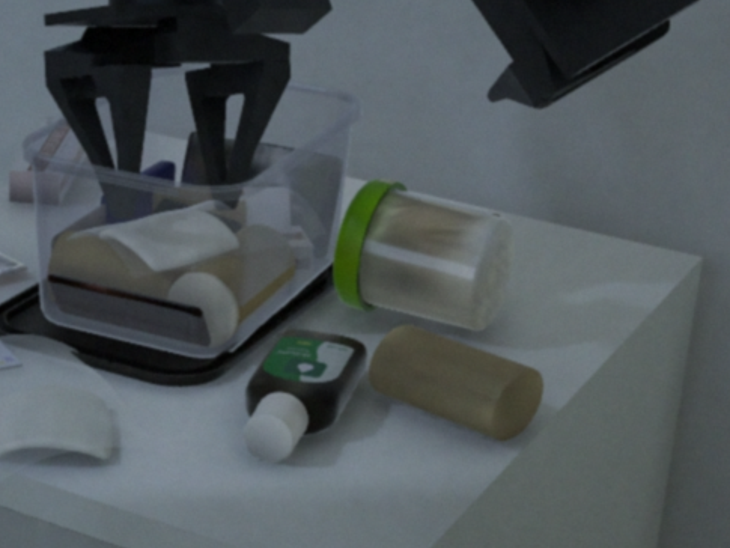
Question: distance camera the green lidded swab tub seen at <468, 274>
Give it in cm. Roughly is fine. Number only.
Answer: 90

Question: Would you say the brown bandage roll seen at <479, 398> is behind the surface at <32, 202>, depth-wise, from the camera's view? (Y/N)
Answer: N

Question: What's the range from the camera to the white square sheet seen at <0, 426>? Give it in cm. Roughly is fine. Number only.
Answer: 78

